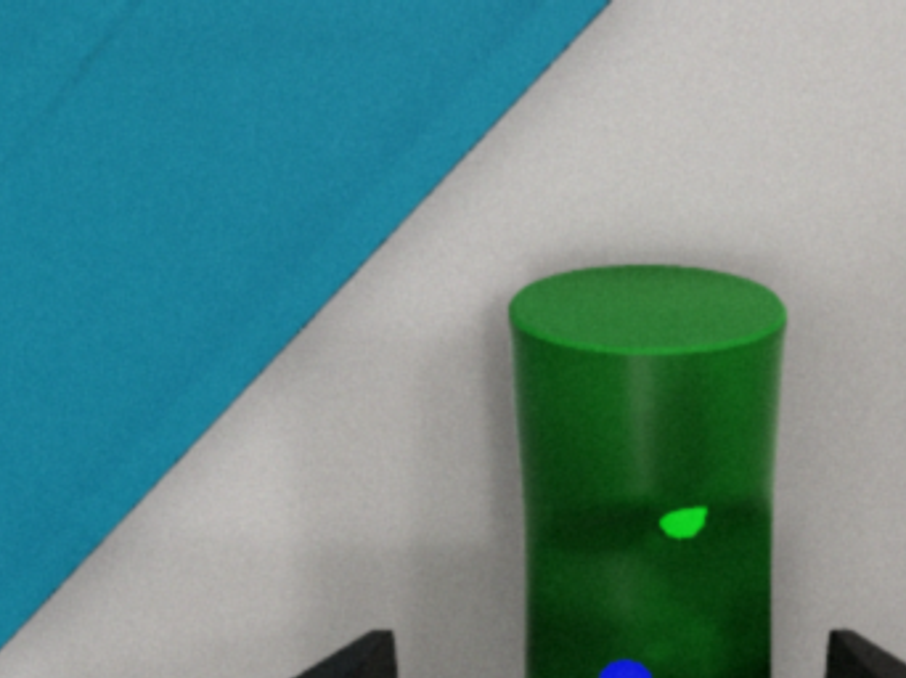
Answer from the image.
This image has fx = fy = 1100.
Input: To aim at point (107, 239), where should the TCP go, across and up or down?
[A] right by 7 centimeters, then up by 5 centimeters
[B] right by 7 centimeters, then down by 5 centimeters
[C] left by 7 centimeters, then down by 5 centimeters
[D] left by 7 centimeters, then up by 5 centimeters
Output: [D] left by 7 centimeters, then up by 5 centimeters
Input: gripper has to go left to reach point (43, 218)?
[A] No
[B] Yes
Output: [B] Yes
Input: How far to go forward till I'm level with point (43, 218)?
[A] 1 centimeter
[B] 2 centimeters
Output: [B] 2 centimeters
